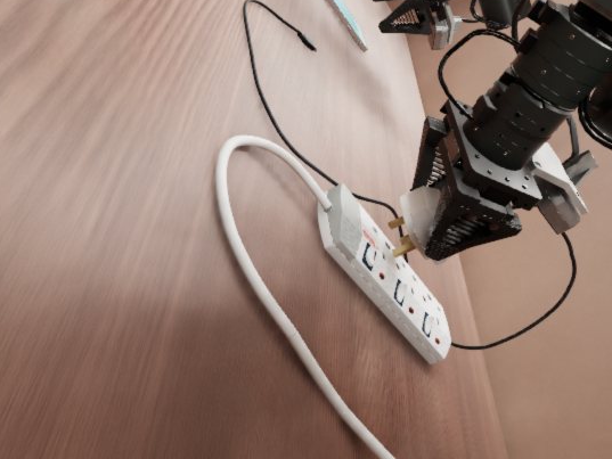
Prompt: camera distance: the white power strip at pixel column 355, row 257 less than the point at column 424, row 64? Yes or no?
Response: yes

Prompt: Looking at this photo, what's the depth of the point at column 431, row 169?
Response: 539 millimetres

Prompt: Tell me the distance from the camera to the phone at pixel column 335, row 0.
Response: 937 millimetres

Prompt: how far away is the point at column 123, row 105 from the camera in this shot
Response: 339 millimetres

